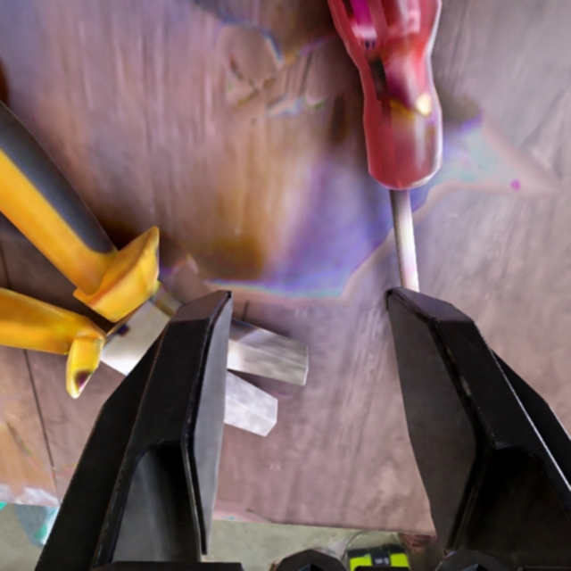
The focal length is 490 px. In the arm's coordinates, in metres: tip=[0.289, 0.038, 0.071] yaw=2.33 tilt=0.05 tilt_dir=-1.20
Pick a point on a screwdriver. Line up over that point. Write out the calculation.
Screwdriver: pixel (388, 46)
Spot straight below the gripper: (307, 205)
Gap right in the image ≈ 0.016 m
Gap up in the image ≈ 0.048 m
Image right, in the arm's axes = (cos(yaw), sin(yaw)) = (cos(2.33), sin(2.33)) = (-0.688, 0.725)
Image up, in the arm's axes = (-sin(yaw), cos(yaw)) = (-0.725, -0.688)
Move = gap right × image right + gap up × image up = 0.016 × (-0.688, 0.725) + 0.048 × (-0.725, -0.688) = (-0.046, -0.021) m
Target = tip + move = (0.289, 0.038) + (-0.046, -0.021) = (0.243, 0.017) m
Length of the move = √((-0.046)² + (-0.021)²) = 0.051 m
Already lined up (within 0.02 m)? 0.051 ≥ 0.02, so no
